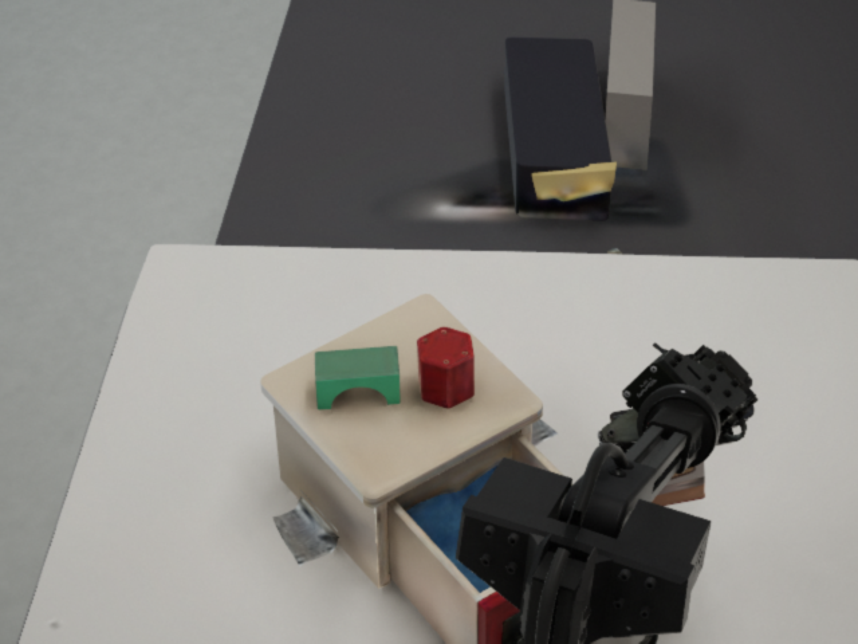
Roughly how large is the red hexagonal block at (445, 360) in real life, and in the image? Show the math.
Real span ≈ 5.7 cm
Opposite edges: (445, 327), (445, 407)
Span in the image = 407 - 327 = 80 px
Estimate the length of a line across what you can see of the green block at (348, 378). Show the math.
Real span ≈ 5.9 cm
Opposite edges: (315, 381), (399, 374)
Span in the image = √((399 - 315)² + (381 - 374)²) = 84 px
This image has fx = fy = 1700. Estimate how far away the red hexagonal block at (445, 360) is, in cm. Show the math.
Depth = focal length × real span / span in the image = 1700 × 5.7 / 80 = 121.1 cm
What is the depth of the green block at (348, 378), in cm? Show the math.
Depth = focal length × real span / span in the image = 1700 × 5.9 / 84 = 119.4 cm
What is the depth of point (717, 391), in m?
0.987
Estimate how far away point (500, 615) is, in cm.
111.2
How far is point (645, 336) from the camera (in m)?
1.405
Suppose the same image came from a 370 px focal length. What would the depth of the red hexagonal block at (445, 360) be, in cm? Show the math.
Depth = focal length × real span / span in the image = 370 × 5.7 / 80 = 26.4 cm
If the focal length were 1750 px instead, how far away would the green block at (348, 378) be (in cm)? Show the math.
Depth = focal length × real span / span in the image = 1750 × 5.9 / 84 = 122.9 cm
